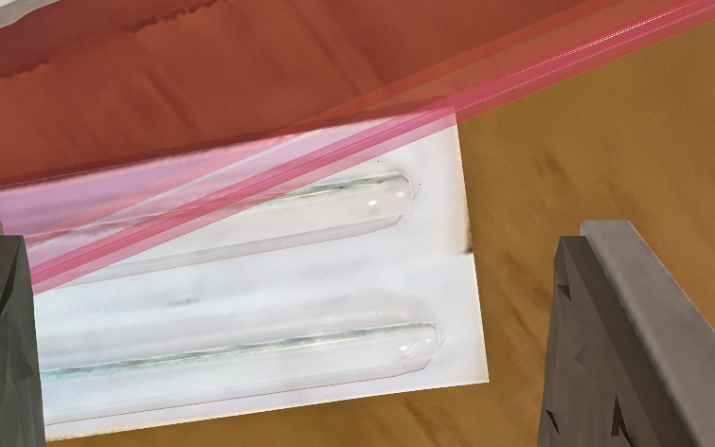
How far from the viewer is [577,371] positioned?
0.094 meters

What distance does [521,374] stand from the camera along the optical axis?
9.11 inches

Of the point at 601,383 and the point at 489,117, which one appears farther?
the point at 489,117

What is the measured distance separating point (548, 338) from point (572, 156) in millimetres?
105

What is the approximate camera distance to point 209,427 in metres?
0.236

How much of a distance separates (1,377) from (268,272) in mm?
122

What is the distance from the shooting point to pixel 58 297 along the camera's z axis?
21.5cm

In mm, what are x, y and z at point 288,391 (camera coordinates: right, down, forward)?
(-13, 31, 229)

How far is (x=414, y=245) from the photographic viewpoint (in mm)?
212

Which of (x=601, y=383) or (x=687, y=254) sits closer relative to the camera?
(x=601, y=383)

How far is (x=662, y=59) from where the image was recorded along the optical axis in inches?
7.78

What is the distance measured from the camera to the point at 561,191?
8.27 inches

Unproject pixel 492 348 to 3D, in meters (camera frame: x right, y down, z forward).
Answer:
(0.025, 0.023, 0.228)

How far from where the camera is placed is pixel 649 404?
0.078m

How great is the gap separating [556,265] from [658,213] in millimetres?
117

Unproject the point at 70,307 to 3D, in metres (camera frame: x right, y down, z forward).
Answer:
(-0.050, 0.015, 0.216)

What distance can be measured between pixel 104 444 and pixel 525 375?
8.1 centimetres

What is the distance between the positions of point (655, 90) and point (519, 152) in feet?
0.077

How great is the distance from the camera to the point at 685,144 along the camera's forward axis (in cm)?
20.6
